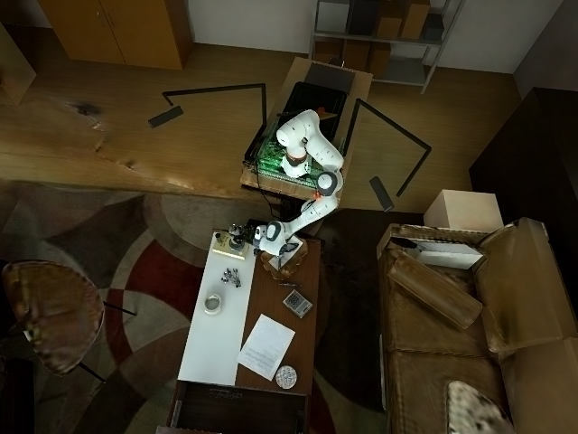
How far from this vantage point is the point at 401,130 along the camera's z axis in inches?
64.77

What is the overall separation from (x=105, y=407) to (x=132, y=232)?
1.17 m

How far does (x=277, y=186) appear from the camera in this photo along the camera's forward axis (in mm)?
2030

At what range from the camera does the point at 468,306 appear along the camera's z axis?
181.0cm

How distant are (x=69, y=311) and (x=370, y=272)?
1909 millimetres

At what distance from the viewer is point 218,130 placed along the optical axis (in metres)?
3.21

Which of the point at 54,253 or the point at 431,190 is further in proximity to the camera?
the point at 431,190

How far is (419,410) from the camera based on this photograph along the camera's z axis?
1.71 m

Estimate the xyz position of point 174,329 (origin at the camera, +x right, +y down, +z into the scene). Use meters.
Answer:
(-0.758, 0.746, 2.272)

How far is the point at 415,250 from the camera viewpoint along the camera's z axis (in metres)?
2.05

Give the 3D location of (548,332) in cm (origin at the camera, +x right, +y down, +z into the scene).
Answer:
(117.8, 52.2, 155.4)

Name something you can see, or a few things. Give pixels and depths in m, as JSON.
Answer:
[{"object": "white board", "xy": [223, 339], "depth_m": 1.870}, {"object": "bolster cushion", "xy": [433, 291], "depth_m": 1.861}, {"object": "grey calculator", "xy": [303, 306], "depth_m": 1.958}, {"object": "white paper sheet", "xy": [264, 338], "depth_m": 1.878}, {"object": "book", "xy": [225, 248], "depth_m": 2.111}]

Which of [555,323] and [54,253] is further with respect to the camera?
[54,253]

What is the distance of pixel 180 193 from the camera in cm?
284.0

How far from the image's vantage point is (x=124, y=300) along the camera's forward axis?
235.5cm

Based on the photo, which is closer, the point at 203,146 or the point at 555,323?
the point at 555,323

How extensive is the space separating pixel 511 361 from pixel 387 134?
2171 mm

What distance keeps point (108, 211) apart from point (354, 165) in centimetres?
208.1
